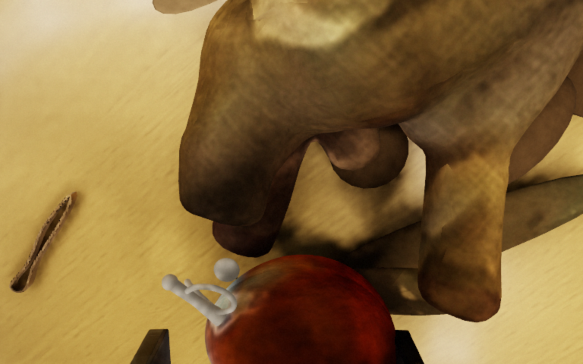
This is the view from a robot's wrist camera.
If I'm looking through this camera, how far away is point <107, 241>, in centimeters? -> Approx. 22.4 centimeters.
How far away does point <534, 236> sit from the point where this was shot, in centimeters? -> Approx. 20.0 centimeters.
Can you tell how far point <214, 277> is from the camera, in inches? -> Approx. 8.9 inches.
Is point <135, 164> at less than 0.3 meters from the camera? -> Yes.
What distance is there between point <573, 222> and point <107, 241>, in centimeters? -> Approx. 21.4 centimeters.
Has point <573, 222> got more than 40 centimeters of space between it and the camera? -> No.
